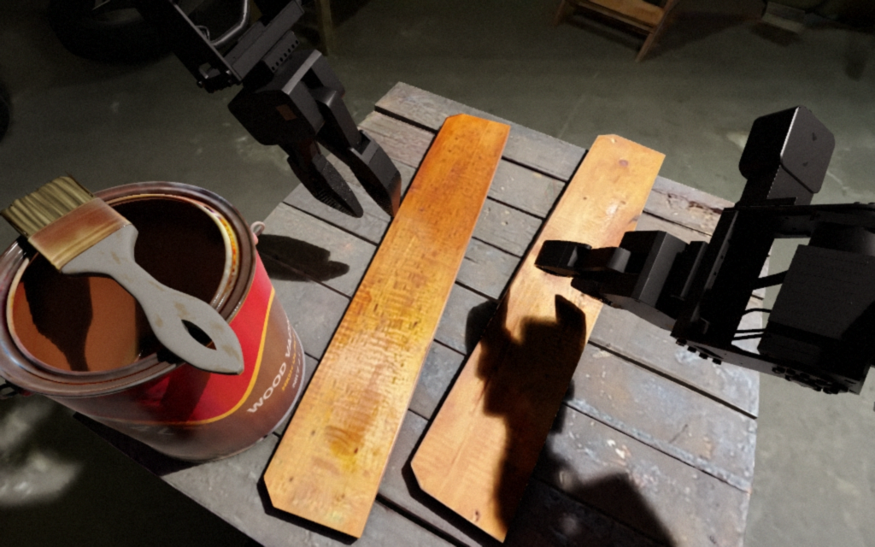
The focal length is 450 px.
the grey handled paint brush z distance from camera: 30.6 centimeters
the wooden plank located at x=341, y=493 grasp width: 10.0 centimeters
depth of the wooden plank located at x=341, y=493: 39.6 centimeters
